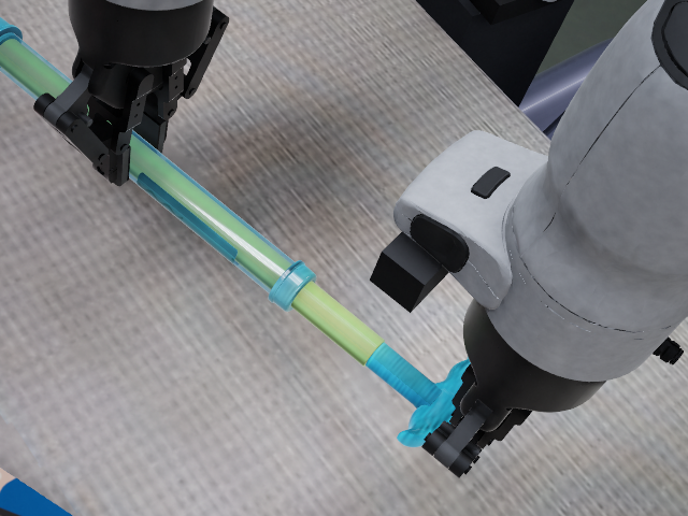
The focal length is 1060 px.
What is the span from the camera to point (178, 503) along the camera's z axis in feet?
2.07

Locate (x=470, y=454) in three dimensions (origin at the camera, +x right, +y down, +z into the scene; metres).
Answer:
(0.064, 0.099, 0.532)

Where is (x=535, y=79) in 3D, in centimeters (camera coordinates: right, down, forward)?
(25.4, -23.7, 139.9)

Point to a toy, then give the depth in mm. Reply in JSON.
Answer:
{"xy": [232, 243], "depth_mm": 634}

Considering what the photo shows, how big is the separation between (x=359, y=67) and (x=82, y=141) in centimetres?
33.6

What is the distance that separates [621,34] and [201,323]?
40.3 cm

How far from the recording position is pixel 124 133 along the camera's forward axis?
613 mm

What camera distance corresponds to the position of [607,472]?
705 millimetres

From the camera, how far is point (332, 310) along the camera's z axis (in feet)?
2.04

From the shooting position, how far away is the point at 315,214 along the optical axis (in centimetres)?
77.1

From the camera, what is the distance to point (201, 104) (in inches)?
31.67

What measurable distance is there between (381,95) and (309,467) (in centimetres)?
32.6

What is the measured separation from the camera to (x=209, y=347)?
69.3 centimetres

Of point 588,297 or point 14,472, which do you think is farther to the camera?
point 14,472

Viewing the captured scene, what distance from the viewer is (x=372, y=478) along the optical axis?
26.25 inches

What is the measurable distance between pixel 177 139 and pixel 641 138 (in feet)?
1.59

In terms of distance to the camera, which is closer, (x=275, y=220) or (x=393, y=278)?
(x=393, y=278)

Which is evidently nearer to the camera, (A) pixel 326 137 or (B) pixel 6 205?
(B) pixel 6 205
